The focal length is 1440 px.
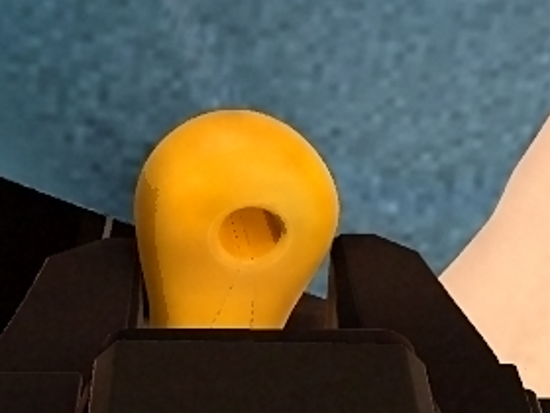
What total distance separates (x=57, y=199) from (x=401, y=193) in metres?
0.05

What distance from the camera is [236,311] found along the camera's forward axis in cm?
18.3

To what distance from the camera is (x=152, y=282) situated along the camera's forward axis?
0.18m

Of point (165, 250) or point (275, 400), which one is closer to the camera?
point (275, 400)

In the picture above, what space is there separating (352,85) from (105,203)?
4.2cm

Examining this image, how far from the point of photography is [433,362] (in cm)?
16.2

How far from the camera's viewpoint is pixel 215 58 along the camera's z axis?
0.21m

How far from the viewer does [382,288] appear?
0.18 metres

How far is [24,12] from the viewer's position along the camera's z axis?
0.20 metres

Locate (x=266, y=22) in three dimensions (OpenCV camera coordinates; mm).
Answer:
(-1, -27, 212)

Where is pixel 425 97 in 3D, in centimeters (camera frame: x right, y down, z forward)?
(2.3, -1.7, 22.1)

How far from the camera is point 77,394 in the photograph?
15.3 centimetres

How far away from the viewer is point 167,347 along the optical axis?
4.74 inches

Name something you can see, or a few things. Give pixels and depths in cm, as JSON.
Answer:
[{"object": "yellow handled knife", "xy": [203, 217], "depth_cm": 17.5}]

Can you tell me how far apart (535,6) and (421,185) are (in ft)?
0.11

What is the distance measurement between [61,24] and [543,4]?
2.80 inches
